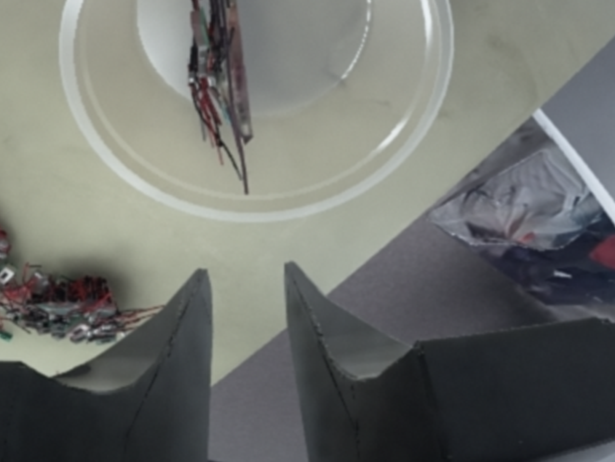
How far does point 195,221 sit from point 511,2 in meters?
0.199

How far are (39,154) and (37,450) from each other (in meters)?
0.239

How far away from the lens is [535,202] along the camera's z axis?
0.899 meters

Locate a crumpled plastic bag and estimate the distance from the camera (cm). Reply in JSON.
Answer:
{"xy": [555, 216], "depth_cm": 92.9}

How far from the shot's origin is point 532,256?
3.910ft

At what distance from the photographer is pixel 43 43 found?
0.199m

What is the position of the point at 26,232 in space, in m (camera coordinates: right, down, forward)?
(-0.163, 0.001, 0.272)

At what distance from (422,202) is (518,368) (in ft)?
0.864

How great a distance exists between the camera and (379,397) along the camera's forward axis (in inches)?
1.87

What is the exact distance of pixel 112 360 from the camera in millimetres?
81

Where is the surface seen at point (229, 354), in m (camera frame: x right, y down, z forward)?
(-0.057, 0.091, 0.374)

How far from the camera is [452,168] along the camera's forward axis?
278 millimetres

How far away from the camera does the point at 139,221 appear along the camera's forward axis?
0.909ft

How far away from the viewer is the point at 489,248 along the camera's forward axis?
115.5cm
